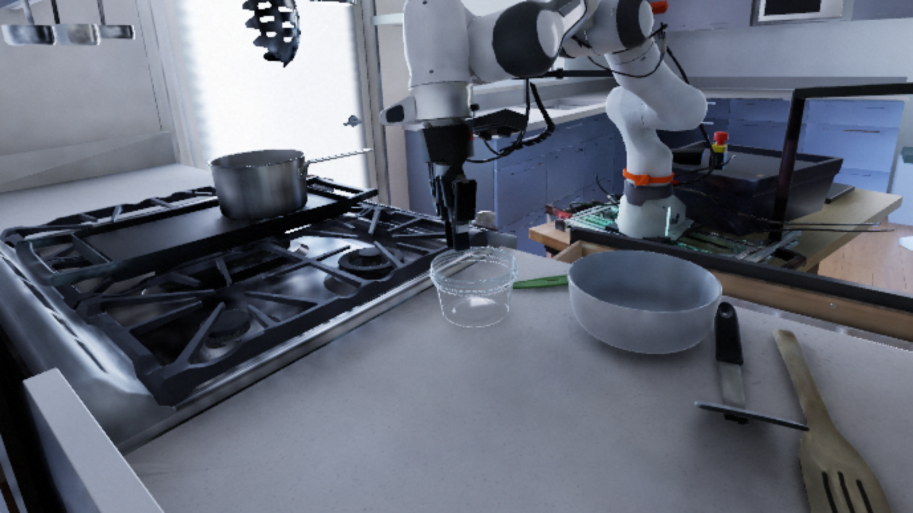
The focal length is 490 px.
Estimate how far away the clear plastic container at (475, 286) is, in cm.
63.8
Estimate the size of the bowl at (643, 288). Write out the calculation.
True size ~ 15.9 cm
Opposite edges: (570, 292), (716, 311)
Size in pixels = sqrt((716 - 570)**2 + (311 - 292)**2) = 147 px
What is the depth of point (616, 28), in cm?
93.4
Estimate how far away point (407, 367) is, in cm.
54.9
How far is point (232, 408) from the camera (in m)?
0.49
